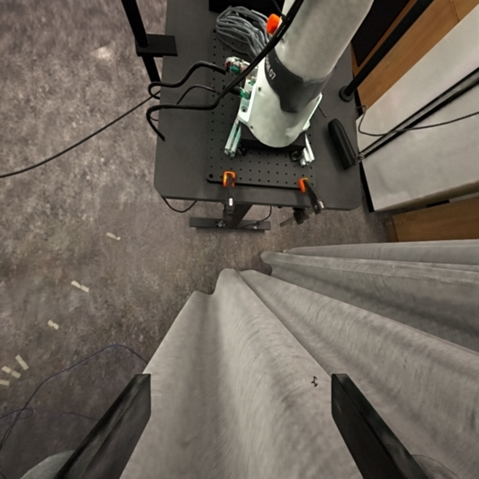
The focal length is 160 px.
**Question:** Figure out the three-component gripper-frame offset to pixel (311, 90). [cm]
**Answer:** right by 12.5, up by 33.2, forward by 18.7

**Question:** Figure out the three-component gripper-frame offset to pixel (261, 443). [cm]
**Answer:** right by 2.1, down by 11.8, forward by 5.8

**Question:** How far off are the gripper fingertips from pixel (417, 290) in cm?
**Answer:** 44.0

